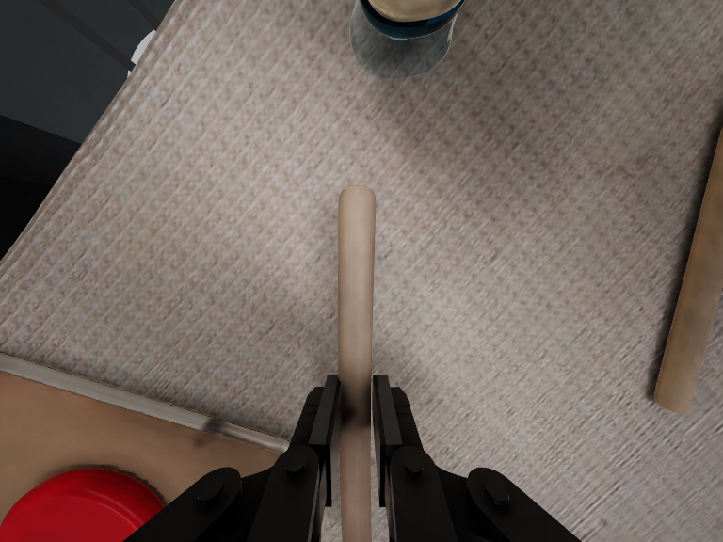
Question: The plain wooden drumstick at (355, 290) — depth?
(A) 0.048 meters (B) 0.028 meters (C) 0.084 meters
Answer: C

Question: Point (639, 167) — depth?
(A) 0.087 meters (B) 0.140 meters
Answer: B

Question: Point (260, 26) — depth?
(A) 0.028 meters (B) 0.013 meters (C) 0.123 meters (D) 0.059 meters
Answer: C

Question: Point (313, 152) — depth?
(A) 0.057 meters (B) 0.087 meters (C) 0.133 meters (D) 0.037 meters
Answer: C

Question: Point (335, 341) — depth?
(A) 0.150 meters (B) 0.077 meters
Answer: A

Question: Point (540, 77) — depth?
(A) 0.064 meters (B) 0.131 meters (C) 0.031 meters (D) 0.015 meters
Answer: B

